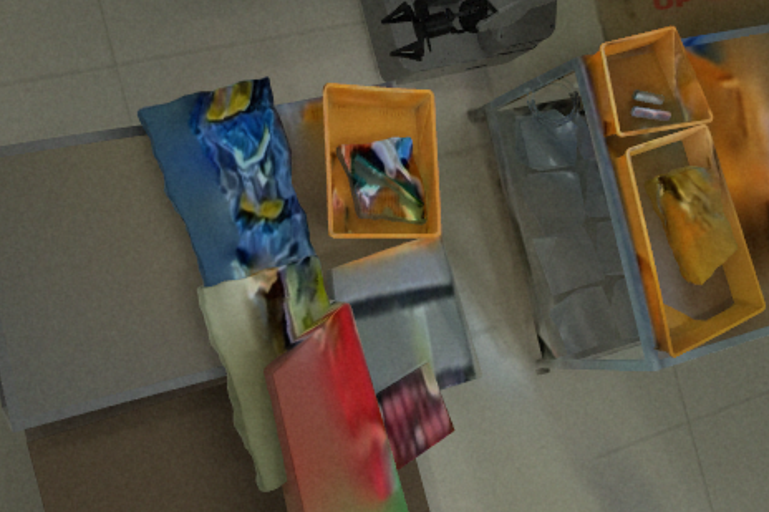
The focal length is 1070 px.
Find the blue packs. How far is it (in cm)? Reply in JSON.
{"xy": [244, 204], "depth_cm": 246.4}
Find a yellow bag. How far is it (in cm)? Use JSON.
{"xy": [696, 193], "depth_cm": 291.8}
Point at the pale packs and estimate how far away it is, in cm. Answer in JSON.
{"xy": [244, 342], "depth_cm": 240.1}
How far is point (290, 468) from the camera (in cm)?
234.4
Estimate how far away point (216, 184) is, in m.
2.45
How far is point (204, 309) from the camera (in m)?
2.38
